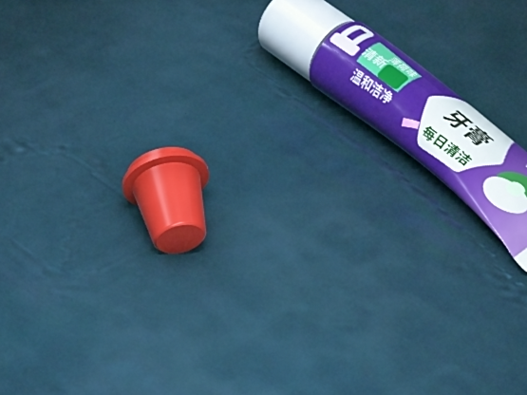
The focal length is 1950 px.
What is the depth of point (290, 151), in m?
0.796
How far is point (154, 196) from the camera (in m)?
0.732
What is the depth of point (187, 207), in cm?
72.8
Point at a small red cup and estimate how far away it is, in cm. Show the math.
Location: (158, 197)
Edge pixels: (161, 251), (167, 147)
Span in the image = √((167 - 161)² + (251 - 147)²) = 104 px
Actual span ≈ 4.0 cm
Depth = focal length · actual span / span in the image = 1950 · 4.0 / 104 = 75.0 cm
